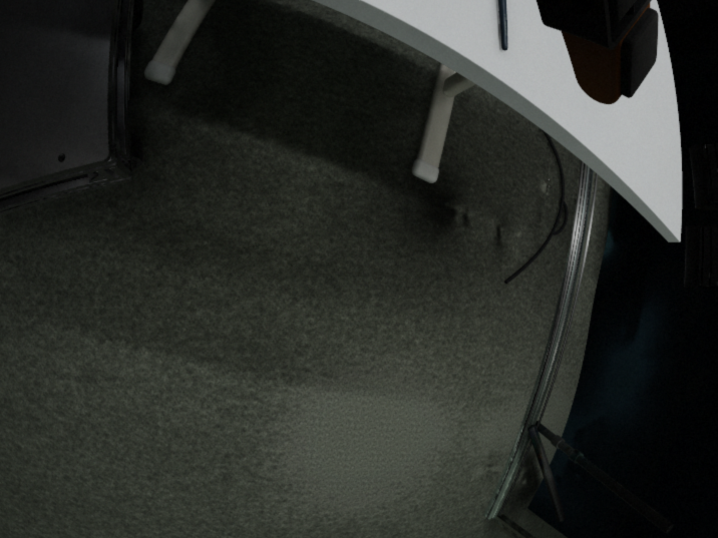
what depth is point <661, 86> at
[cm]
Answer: 33.7 centimetres.
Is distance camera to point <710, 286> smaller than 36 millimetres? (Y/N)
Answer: N.
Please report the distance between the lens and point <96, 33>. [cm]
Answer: 29.5 centimetres.
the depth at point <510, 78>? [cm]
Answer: 21.9 centimetres.
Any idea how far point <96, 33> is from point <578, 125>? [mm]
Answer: 525 millimetres.
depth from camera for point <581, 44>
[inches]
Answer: 2.8 inches.
